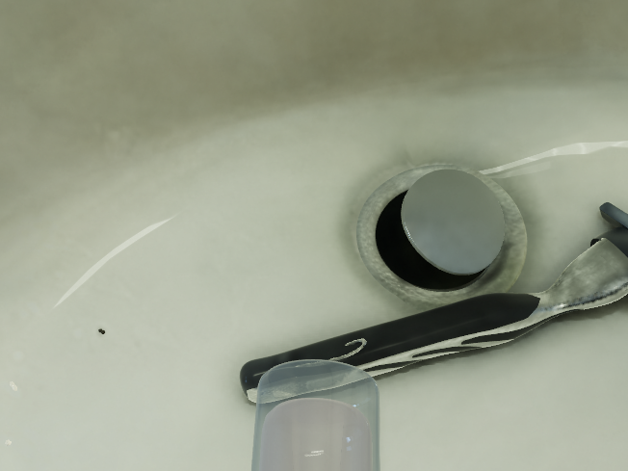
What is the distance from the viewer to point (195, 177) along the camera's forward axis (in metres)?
0.245

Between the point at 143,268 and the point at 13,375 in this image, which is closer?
the point at 13,375

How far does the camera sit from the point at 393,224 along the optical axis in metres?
0.255

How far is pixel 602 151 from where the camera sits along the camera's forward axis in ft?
0.834

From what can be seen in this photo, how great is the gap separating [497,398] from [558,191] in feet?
0.249

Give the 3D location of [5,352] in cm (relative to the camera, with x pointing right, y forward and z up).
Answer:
(-8.7, 21.4, -3.3)

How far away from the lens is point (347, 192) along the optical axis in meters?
0.256

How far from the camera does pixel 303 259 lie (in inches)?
9.54

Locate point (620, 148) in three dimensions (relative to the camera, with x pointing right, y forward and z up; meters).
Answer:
(0.101, 0.253, 0.028)

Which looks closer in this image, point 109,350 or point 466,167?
point 109,350

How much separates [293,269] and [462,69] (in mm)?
88

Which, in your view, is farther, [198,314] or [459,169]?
[459,169]

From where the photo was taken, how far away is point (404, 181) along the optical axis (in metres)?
0.261

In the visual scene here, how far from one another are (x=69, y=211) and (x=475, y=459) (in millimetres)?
137

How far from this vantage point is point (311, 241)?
9.70 inches

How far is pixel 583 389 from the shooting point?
0.718ft

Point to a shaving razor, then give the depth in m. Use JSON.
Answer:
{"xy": [627, 248], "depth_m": 0.226}

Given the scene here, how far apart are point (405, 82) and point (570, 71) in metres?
0.054
